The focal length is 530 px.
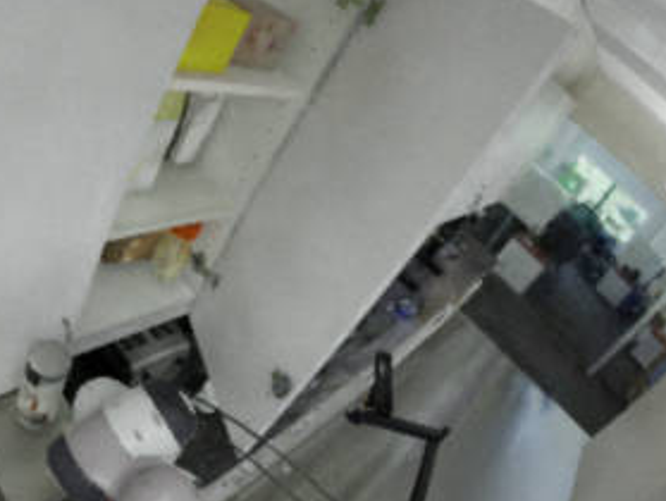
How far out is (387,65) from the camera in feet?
2.800

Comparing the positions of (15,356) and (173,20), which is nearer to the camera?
(173,20)

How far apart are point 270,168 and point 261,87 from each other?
0.246m

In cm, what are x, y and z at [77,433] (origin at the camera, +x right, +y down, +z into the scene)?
(-32.3, 23.1, 59.5)

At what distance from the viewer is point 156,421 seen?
62.8 centimetres

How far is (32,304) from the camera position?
747 millimetres

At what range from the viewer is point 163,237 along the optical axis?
1187mm

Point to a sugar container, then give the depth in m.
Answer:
(34, 399), 0.780 m

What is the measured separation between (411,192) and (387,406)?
0.486m

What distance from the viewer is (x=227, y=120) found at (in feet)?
3.642

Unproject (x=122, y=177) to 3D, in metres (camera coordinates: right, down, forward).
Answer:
(-0.301, -0.109, 0.726)

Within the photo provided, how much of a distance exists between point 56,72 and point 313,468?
2.715m

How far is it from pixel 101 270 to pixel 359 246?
64.0cm

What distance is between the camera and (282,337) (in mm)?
973

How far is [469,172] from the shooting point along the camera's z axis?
0.709 metres

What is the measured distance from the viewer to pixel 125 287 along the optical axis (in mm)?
1142

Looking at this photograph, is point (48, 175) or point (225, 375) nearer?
point (48, 175)

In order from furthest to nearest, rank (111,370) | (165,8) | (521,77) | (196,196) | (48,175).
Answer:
(111,370)
(196,196)
(521,77)
(48,175)
(165,8)
